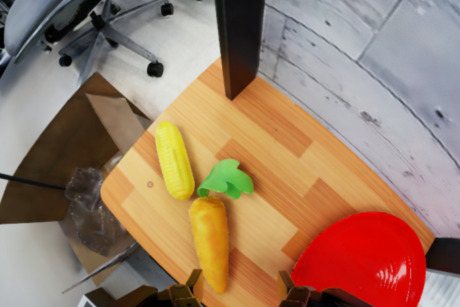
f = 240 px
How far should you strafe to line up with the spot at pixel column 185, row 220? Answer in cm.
Left: 6.1cm.
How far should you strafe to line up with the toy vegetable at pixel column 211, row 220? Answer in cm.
Left: 2.7cm.
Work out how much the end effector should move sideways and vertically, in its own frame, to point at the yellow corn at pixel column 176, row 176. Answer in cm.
Left: 6.3cm and up: 8.3cm.
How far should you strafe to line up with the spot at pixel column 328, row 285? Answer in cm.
Right: 9.8cm.
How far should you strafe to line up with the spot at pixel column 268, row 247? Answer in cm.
Right: 3.0cm.
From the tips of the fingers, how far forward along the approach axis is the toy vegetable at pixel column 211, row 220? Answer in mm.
Approx. 46mm.
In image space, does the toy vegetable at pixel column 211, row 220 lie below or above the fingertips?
Above.
